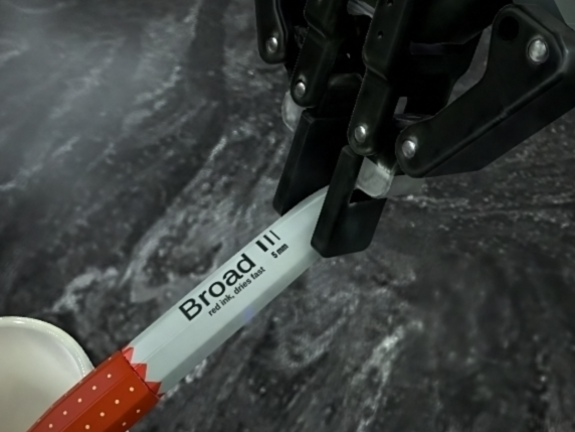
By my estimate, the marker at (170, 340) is 27.9 cm from the camera.
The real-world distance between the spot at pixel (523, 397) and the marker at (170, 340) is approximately 25.0 cm.
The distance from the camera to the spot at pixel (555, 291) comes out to 51.1 cm.
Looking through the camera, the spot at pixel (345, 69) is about 28.5 cm away.
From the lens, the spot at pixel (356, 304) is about 51.4 cm away.
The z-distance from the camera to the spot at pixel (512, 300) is 50.9 cm.
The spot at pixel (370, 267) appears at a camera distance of 53.1 cm.
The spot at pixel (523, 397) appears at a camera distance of 46.8 cm.
